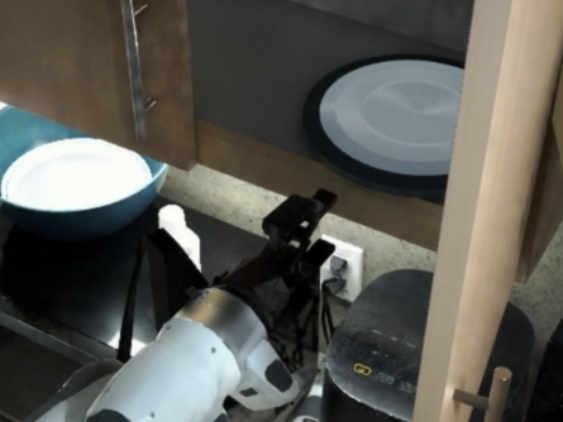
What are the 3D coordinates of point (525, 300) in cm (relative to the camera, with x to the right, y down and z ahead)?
(34.2, 12.5, 162.4)

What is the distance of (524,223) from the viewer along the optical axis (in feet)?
3.72

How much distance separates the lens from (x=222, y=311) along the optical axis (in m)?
1.05

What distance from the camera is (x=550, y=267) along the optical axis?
61.57 inches

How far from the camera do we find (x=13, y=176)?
175.5cm

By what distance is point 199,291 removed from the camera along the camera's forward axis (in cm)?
107.5

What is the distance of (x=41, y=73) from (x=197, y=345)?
51.3 centimetres

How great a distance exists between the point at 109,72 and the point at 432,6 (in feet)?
1.32

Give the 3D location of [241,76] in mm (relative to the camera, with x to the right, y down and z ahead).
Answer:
(-49, -162, 1396)

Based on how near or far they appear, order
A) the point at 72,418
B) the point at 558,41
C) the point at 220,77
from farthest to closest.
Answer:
the point at 220,77 → the point at 72,418 → the point at 558,41

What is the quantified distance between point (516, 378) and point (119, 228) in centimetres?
59.7

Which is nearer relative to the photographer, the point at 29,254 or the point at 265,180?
the point at 265,180

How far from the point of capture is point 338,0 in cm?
148.6

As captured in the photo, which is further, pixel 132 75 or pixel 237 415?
pixel 237 415

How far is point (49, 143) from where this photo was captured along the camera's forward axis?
5.935 ft

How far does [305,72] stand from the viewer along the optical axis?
1.40 metres

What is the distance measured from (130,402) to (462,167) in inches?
17.33
